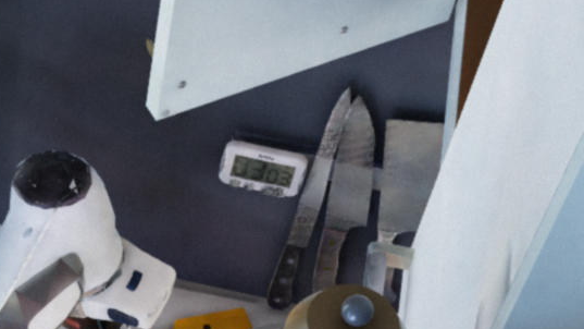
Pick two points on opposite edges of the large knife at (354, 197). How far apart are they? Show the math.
Actual span ≈ 4.2 cm
Opposite edges: (329, 192), (369, 200)
Apparent span = √((369 - 329)² + (200 - 192)²) = 41 px
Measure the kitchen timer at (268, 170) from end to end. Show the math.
Actual span ≈ 8.6 cm
Opposite edges: (220, 159), (303, 178)
Apparent span = √((303 - 220)² + (178 - 159)²) = 85 px
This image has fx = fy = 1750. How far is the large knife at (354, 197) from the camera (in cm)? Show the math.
Depth = focal length · actual span / apparent span = 1750 · 4.2 / 41 = 179.3 cm
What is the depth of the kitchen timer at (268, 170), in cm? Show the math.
Depth = focal length · actual span / apparent span = 1750 · 8.6 / 85 = 177.1 cm
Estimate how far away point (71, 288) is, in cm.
155.6
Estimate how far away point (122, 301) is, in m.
1.63
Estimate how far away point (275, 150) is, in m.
1.75
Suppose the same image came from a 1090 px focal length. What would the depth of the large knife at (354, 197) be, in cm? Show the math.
Depth = focal length · actual span / apparent span = 1090 · 4.2 / 41 = 111.7 cm
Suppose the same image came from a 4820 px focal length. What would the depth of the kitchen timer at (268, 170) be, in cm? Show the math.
Depth = focal length · actual span / apparent span = 4820 · 8.6 / 85 = 487.7 cm
